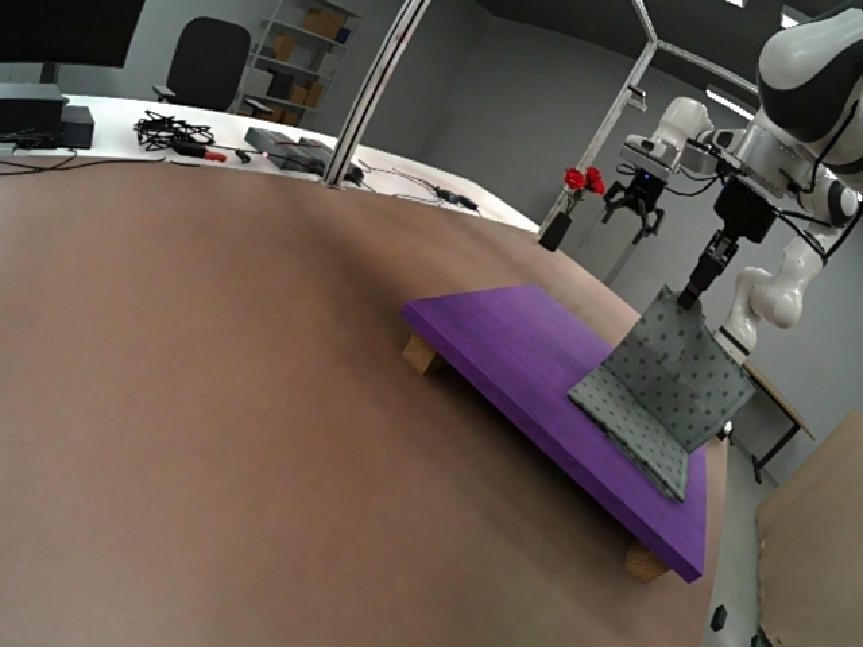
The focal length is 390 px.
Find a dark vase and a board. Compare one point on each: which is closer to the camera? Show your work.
Dark vase: at (554, 233), depth ≈ 158.5 cm
Board: at (487, 339), depth ≈ 47.0 cm
Depths: 47.0 < 158.5
Closer to the camera: board
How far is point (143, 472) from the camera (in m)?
0.21
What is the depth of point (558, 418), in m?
0.40
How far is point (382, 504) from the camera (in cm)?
30.3
